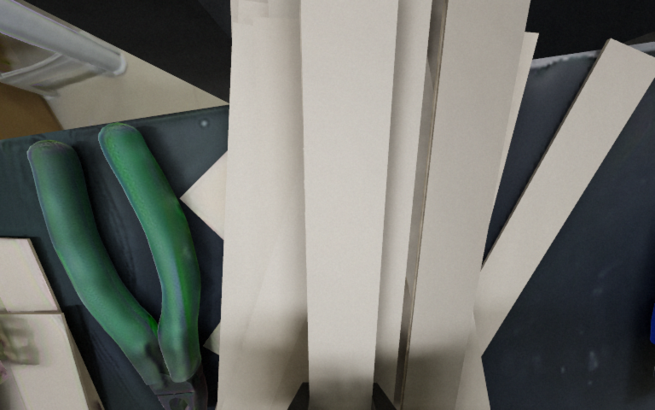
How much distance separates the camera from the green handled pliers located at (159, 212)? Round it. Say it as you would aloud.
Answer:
Nine centimetres.
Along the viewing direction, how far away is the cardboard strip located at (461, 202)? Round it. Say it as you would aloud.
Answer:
Nine centimetres.
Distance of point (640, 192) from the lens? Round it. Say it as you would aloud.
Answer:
Eleven centimetres.
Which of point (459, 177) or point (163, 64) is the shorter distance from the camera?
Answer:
Point (459, 177).
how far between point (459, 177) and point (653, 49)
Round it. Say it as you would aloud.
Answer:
Ten centimetres.
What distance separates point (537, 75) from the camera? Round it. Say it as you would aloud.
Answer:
Nine centimetres.
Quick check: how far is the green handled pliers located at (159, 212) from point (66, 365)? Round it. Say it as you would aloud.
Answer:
Twelve centimetres.
